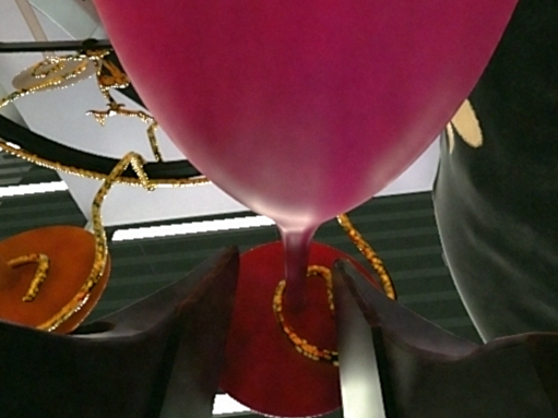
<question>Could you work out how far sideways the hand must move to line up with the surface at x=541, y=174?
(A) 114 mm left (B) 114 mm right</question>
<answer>B</answer>
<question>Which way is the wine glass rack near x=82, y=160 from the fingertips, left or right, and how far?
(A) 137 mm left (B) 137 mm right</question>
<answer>A</answer>
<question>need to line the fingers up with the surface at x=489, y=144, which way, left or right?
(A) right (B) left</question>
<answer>A</answer>
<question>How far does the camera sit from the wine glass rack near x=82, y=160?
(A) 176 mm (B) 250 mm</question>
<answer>B</answer>
